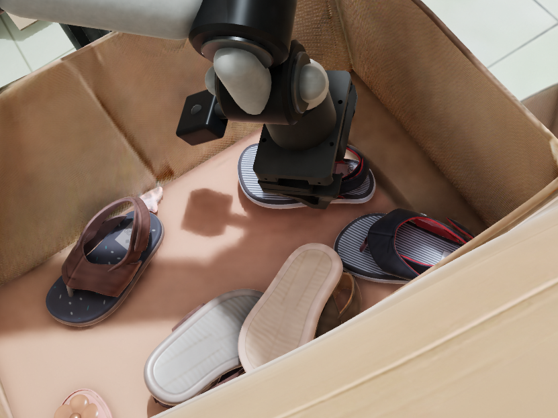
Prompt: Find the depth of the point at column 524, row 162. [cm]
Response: 53.9

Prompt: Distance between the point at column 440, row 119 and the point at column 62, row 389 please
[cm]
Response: 41.8

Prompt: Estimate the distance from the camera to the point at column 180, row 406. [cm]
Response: 40.4

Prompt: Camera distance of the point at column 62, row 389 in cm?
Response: 69.5

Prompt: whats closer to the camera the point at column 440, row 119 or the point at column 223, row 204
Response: point at column 440, row 119

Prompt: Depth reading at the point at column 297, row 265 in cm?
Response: 66.0

